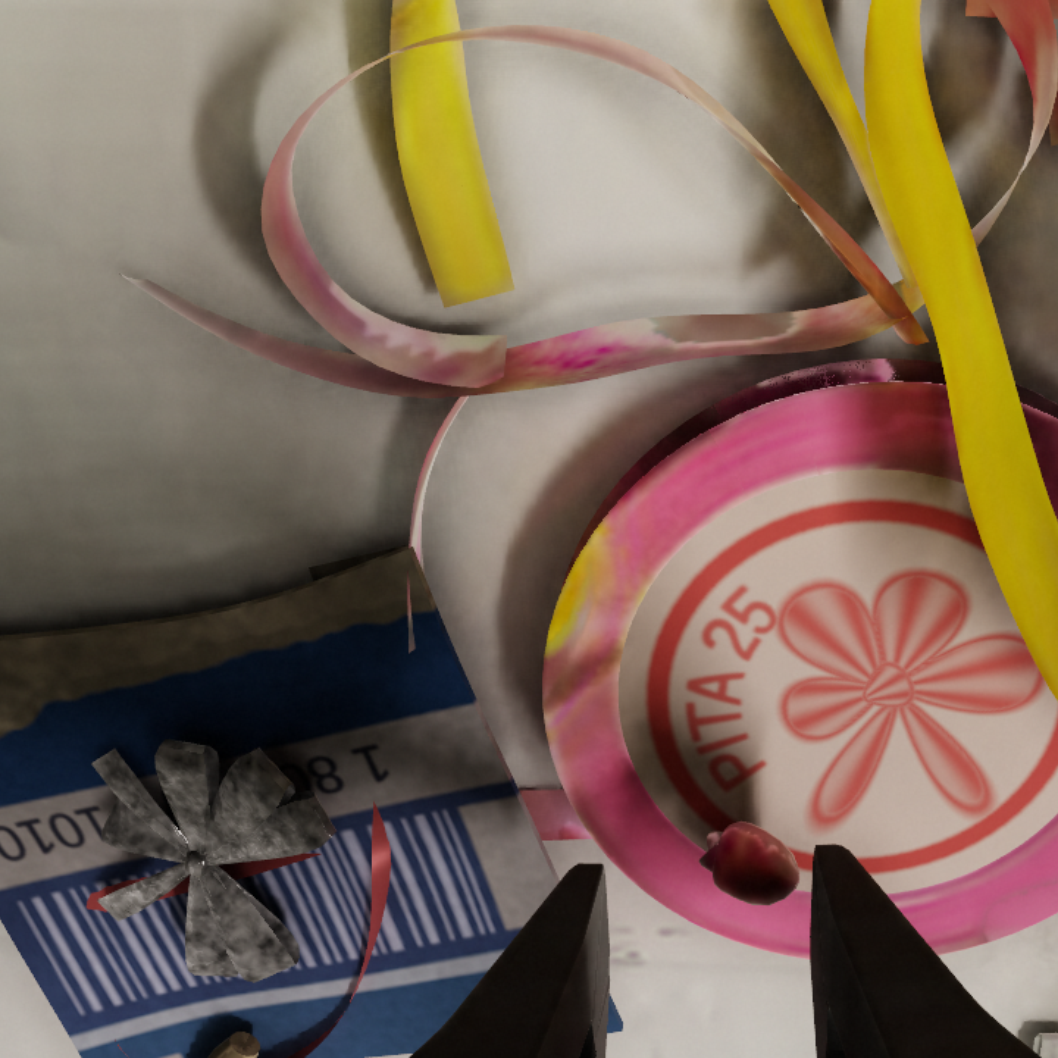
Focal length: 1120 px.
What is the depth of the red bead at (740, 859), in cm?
11.1
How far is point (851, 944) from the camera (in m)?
0.084
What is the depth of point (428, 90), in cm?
9.3
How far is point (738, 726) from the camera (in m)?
0.116
